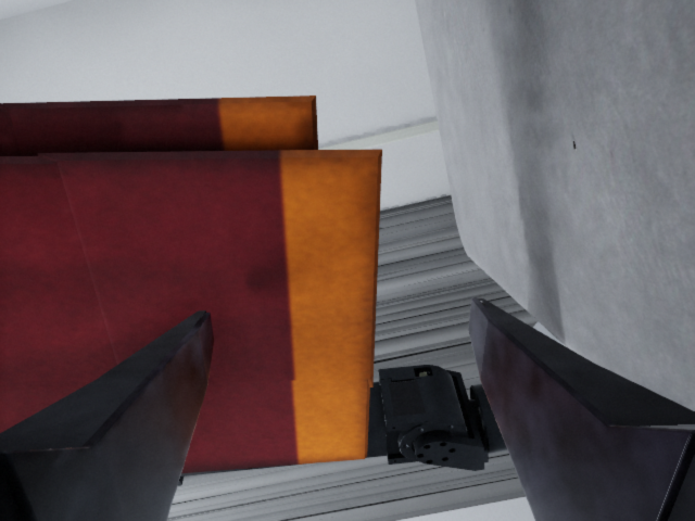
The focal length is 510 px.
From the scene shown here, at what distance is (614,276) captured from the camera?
0.914 feet

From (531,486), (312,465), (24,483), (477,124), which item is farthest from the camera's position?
(312,465)

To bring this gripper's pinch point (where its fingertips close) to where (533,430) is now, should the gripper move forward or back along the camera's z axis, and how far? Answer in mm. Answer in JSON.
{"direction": "back", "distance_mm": 33}

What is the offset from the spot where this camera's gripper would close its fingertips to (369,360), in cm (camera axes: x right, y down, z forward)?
(0.8, 1.4, 2.2)

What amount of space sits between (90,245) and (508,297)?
1453 millimetres

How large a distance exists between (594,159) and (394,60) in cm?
121.2

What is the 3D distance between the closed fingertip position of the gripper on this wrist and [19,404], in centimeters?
10.6

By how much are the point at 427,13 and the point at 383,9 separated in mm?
791

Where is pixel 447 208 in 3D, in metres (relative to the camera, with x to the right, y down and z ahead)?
(0.285, -0.146, 1.432)

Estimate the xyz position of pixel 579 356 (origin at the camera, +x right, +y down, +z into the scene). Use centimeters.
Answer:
(4.5, 1.9, 9.7)

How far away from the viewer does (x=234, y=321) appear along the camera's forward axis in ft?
0.469

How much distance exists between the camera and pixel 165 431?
0.098m

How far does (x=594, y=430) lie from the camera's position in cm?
7.8

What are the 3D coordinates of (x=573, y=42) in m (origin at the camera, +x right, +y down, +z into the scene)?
(0.119, -0.115, 0.266)

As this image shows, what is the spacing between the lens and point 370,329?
147 mm

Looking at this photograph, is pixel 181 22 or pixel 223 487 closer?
pixel 181 22

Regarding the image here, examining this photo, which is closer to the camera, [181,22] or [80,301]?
[80,301]

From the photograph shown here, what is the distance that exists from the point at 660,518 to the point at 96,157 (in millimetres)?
126

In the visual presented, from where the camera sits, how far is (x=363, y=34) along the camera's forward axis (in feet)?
4.494

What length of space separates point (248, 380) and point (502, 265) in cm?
43.3

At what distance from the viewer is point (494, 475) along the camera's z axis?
158.0 cm

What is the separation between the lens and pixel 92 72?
141.1 cm

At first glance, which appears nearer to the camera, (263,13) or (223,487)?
(263,13)

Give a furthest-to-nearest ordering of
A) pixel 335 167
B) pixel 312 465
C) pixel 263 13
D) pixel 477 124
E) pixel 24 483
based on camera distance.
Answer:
pixel 312 465 → pixel 263 13 → pixel 477 124 → pixel 335 167 → pixel 24 483

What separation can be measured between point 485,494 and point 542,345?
1.695 m

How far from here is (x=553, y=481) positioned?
92mm

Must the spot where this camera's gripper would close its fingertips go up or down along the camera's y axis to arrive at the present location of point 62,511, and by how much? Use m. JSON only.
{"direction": "down", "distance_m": 0.017}
